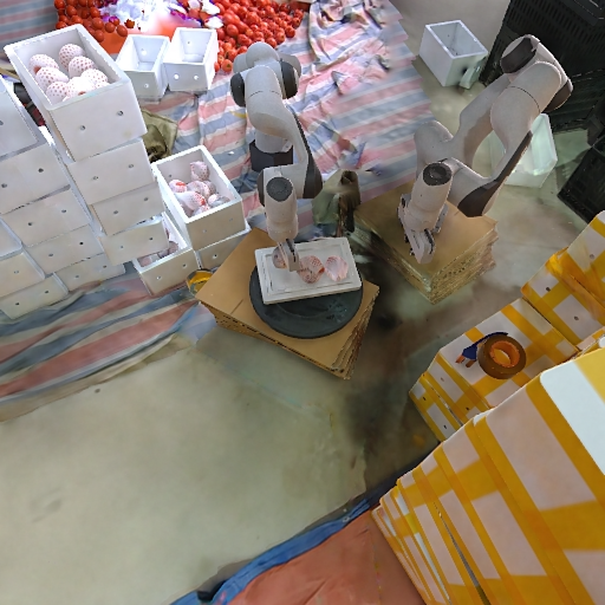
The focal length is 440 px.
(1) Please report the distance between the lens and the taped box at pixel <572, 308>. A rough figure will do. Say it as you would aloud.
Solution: one hundred eighteen centimetres
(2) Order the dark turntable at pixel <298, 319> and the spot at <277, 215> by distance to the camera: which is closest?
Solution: the spot at <277, 215>
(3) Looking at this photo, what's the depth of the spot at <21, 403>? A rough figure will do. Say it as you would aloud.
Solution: one hundred forty-six centimetres
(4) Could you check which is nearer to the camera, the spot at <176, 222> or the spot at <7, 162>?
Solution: the spot at <7, 162>
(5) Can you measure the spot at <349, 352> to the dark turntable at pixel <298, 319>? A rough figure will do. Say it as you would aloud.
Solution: twenty centimetres
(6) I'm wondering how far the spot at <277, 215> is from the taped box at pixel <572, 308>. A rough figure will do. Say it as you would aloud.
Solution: eighty-three centimetres
